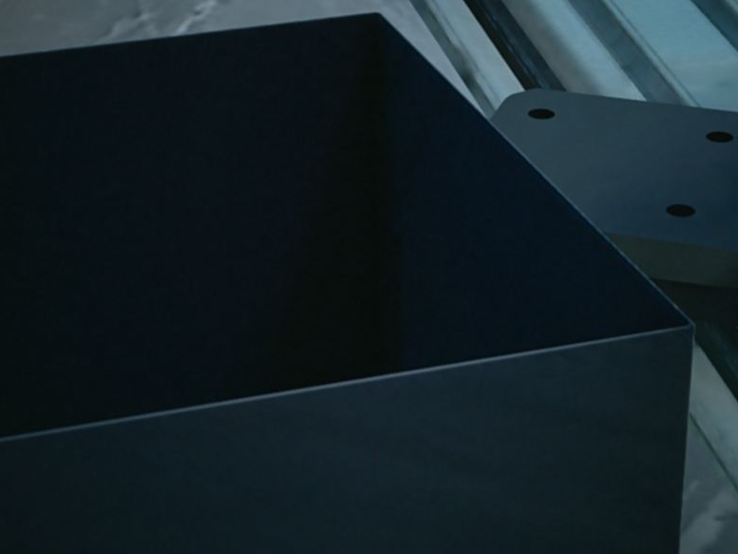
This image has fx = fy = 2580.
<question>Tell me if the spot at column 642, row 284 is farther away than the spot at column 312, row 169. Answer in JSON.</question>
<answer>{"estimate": false}</answer>
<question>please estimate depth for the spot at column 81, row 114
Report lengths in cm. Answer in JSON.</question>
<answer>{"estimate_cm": 43.4}</answer>
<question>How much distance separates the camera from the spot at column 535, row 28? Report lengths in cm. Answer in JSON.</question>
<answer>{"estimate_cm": 66.5}</answer>
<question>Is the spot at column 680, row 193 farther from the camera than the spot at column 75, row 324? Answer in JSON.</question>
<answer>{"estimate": true}</answer>
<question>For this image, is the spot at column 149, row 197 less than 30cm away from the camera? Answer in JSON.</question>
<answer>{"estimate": false}</answer>
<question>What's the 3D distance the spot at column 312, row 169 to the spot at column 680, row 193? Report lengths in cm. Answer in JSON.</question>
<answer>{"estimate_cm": 10.9}</answer>
